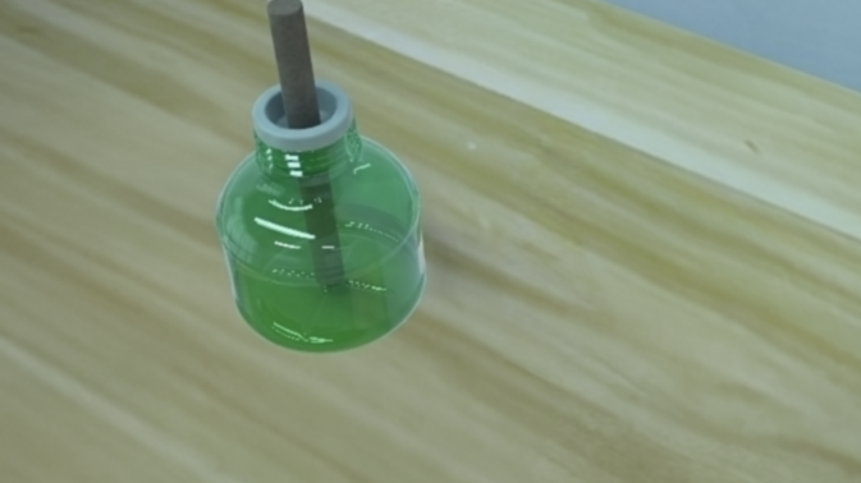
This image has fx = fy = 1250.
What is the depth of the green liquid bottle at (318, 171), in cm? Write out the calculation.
Physical size ≈ 4.0 cm
Endpoints: (220, 196), (392, 154)
Apparent size = √((392 - 220)² + (196 - 154)²) = 177 px
Depth = focal length × physical size / apparent size = 1250 × 4.0 / 177 = 28.2 cm
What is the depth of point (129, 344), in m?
0.295
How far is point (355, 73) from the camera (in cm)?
37.3
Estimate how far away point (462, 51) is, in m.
0.382
